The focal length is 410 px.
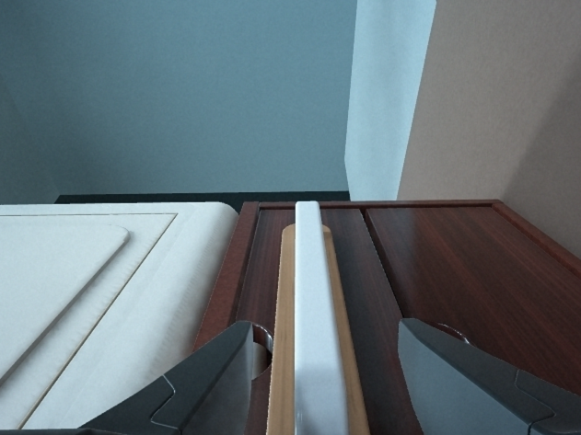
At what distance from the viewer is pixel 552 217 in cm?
26.4

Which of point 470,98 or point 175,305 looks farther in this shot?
point 470,98

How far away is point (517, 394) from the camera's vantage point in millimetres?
64

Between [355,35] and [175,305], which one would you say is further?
[355,35]

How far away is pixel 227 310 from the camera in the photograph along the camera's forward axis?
19.5cm

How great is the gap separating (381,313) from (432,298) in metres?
0.030

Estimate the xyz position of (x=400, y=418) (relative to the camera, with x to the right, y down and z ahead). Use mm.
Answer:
(37, 68, 139)

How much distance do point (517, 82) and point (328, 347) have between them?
0.280 metres

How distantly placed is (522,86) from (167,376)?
1.045 feet

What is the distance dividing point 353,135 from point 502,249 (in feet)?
3.583

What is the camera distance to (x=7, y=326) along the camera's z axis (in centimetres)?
17.1

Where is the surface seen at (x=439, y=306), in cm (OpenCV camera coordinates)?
(7.2, 4.3, 19.9)

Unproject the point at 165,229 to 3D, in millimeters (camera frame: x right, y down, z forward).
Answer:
(-83, 8, 272)

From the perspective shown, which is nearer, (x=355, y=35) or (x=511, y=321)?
(x=511, y=321)

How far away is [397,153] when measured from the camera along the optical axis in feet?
2.392

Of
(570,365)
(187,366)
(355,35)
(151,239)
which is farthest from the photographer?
(355,35)

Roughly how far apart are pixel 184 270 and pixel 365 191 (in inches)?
35.75

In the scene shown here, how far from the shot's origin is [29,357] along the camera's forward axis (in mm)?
158

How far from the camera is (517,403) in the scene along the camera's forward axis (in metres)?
0.062

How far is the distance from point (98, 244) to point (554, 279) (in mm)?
258

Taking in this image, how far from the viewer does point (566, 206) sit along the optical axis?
25.0cm

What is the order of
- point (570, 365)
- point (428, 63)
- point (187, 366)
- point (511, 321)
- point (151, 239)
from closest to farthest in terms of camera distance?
point (187, 366) → point (570, 365) → point (511, 321) → point (151, 239) → point (428, 63)

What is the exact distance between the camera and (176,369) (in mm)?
77
